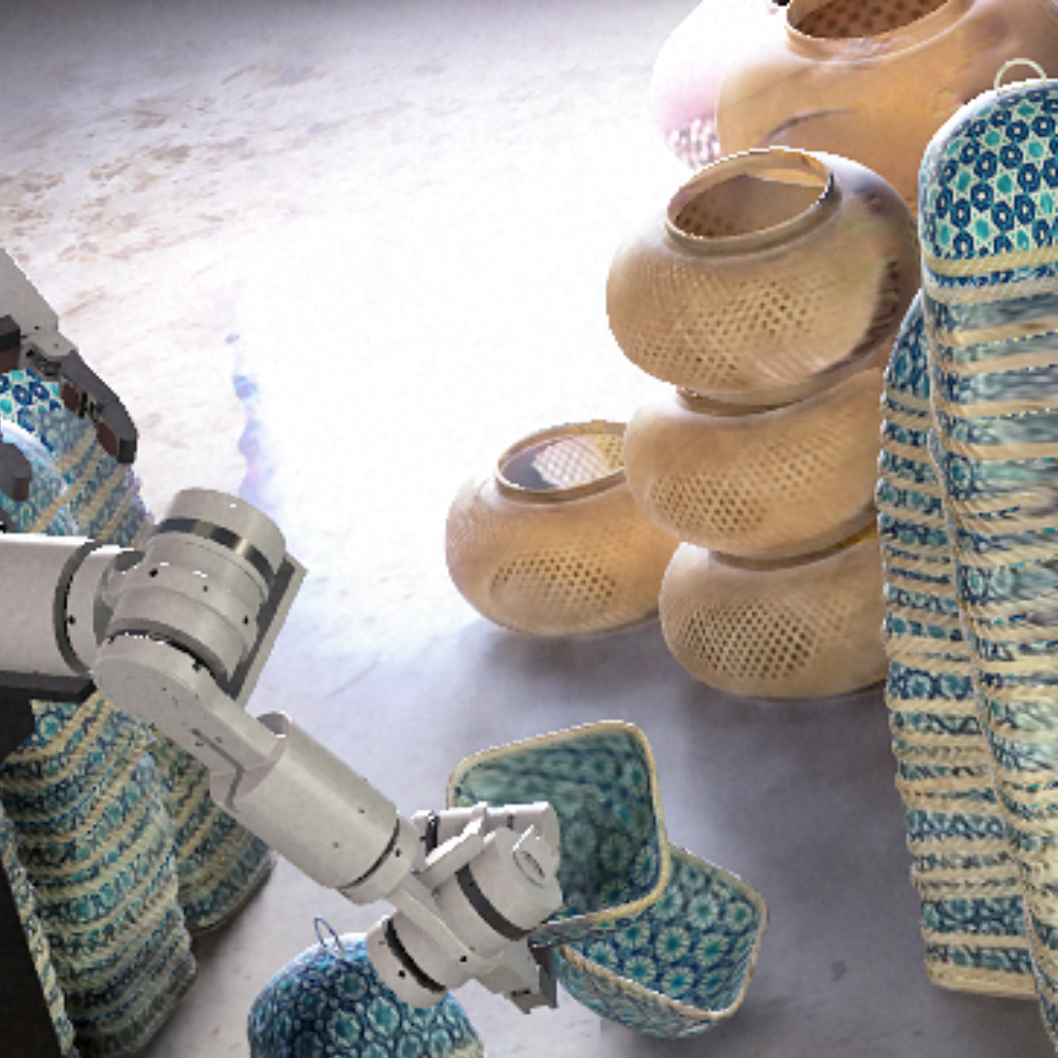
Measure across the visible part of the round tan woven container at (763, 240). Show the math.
Real span ≈ 30.5 cm
Edges: (763, 149), (763, 405)
Span in the image = 405 - 149 = 256 px
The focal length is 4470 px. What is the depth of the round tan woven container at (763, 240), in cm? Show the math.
Depth = focal length × real span / span in the image = 4470 × 30.5 / 256 = 532.6 cm
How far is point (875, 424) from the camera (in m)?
5.034
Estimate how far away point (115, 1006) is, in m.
4.873
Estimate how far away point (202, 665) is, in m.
3.559
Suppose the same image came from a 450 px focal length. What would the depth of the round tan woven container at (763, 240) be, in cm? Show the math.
Depth = focal length × real span / span in the image = 450 × 30.5 / 256 = 53.6 cm
